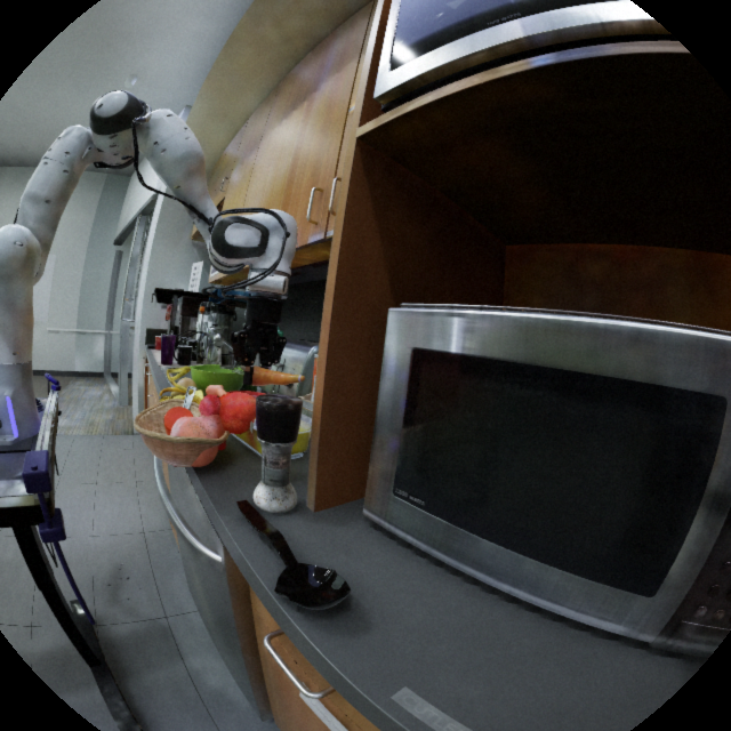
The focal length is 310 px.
I need to know which of the orange carrot at (257, 380) and the brown wicker basket at (157, 438) is farther from the camera.
Answer:
The orange carrot
I'd like to know the distance between the black ladle at (304, 593) and the cabinet door at (335, 89). No need to be exact. Spell it out.
Answer:
One hundred twenty-two centimetres
the cabinet door at (335, 89) or the countertop microwave at (570, 511) nearer to camera
Answer:
The countertop microwave
How far is the black ladle at (304, 593) from where the picture was taken? No need to be exact. Spell it out.
Answer:
Twenty-three centimetres
How far is the brown wicker basket at (157, 438) located from the countertop microwave at (570, 511)? No need to be exact. Spell it out.
Answer:
Forty-nine centimetres
Can you tell how far pixel (378, 549) is from the camera? No need to be exact. Spell it out.
Answer:
Thirty-one centimetres
